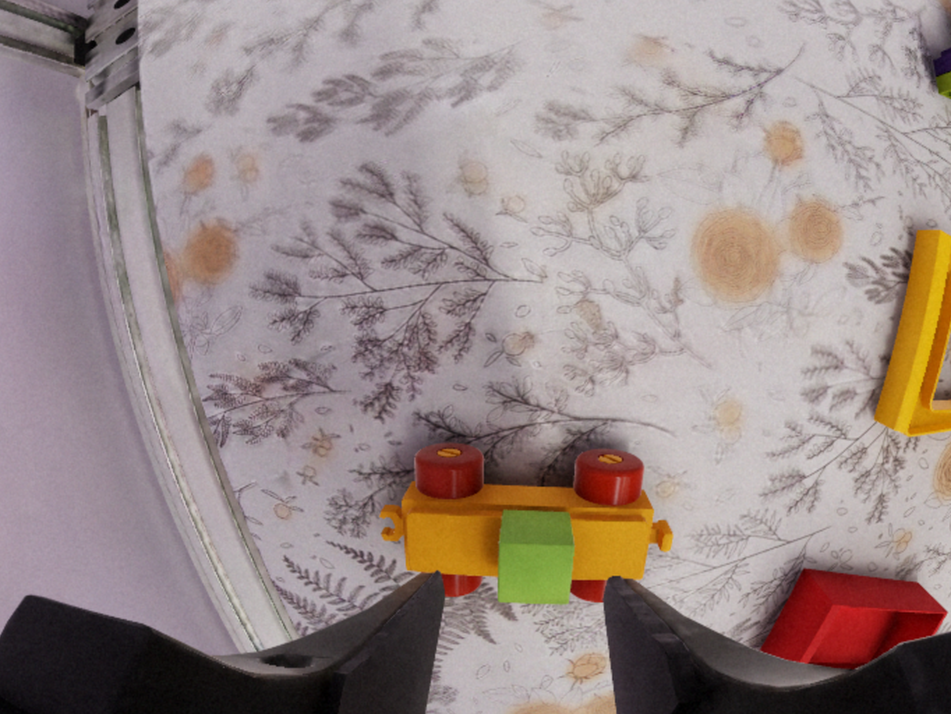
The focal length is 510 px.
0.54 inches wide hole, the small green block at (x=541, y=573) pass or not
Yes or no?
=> no
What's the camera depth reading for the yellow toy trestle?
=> roughly 6.9 inches
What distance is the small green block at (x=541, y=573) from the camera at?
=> roughly 6.6 inches
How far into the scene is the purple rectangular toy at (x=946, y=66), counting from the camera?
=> roughly 5.3 inches
